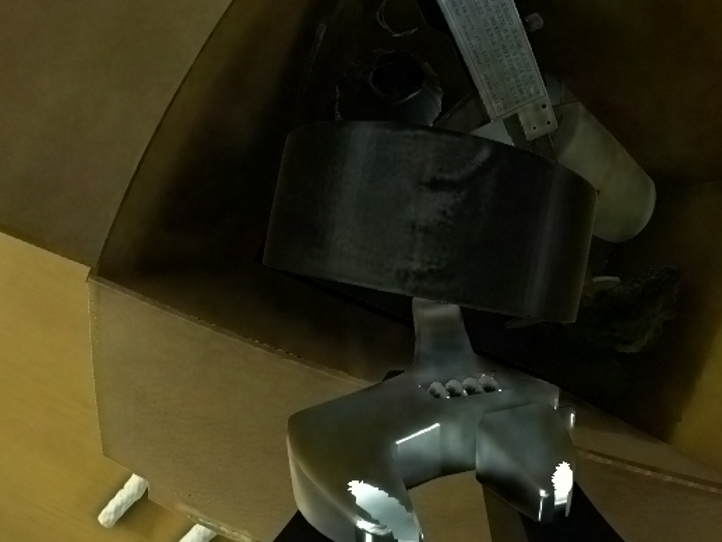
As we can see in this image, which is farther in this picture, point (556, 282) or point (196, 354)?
point (556, 282)

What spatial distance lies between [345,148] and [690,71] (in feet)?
0.52

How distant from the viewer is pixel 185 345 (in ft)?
0.41

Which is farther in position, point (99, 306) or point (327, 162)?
point (327, 162)

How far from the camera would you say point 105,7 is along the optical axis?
3.99 inches

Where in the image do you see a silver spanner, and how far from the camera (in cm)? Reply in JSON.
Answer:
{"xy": [383, 443], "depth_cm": 6.0}

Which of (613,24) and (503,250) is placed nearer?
(503,250)

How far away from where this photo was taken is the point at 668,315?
238 mm

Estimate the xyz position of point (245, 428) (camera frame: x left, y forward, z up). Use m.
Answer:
(0.033, 0.136, -0.043)

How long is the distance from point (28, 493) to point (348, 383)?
391 millimetres

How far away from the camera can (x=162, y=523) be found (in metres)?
0.35

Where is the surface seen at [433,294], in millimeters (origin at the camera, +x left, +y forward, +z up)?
(-20, 140, -6)

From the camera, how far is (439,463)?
0.216 ft

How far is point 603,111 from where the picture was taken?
0.849 feet

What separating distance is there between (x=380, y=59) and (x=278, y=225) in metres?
0.11

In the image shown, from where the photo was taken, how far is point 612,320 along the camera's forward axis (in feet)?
0.78

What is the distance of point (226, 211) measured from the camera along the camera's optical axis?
22.1 cm

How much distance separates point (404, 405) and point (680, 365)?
0.738ft
